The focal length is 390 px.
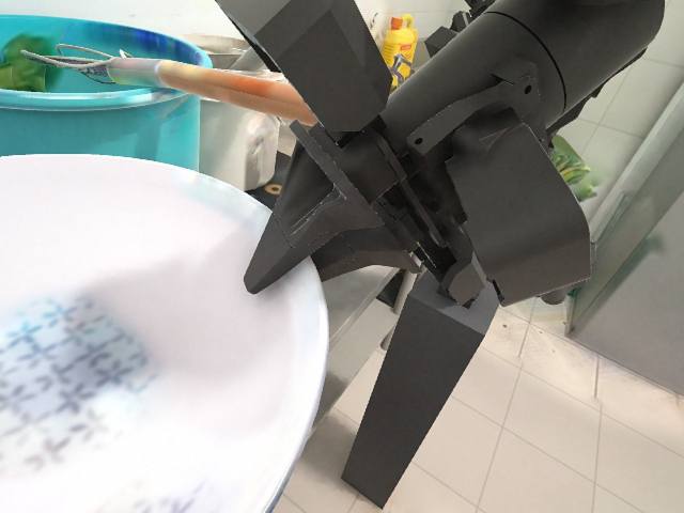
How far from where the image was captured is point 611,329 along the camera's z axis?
1.63 m

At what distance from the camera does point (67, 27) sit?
21.93 inches

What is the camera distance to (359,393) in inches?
53.31

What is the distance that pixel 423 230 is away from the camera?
20.9 centimetres

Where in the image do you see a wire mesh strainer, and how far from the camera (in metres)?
(236,84), 0.311 metres

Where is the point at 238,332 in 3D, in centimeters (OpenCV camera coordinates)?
(-5.0, 3.7, 18.7)

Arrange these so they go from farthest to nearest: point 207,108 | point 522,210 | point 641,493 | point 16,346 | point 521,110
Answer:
1. point 641,493
2. point 207,108
3. point 16,346
4. point 521,110
5. point 522,210

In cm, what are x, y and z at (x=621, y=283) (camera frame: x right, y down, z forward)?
(110.1, 10.7, 152.4)

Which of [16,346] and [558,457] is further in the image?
[558,457]

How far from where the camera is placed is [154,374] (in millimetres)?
184

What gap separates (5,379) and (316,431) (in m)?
1.17

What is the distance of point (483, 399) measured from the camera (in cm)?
141.5

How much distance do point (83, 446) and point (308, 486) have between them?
43.55 inches

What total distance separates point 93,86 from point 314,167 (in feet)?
2.02

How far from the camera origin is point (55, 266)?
0.21 metres

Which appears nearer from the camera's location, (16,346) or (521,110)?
(521,110)

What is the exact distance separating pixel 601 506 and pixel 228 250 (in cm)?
150.3

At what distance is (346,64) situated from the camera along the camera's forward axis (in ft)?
0.34
